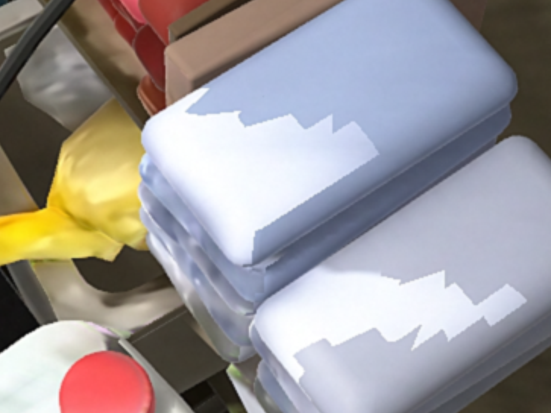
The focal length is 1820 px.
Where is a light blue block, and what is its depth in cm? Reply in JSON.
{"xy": [439, 85], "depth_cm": 112.2}
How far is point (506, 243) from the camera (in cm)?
111.1
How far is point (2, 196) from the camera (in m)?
1.45
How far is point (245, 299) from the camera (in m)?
1.16
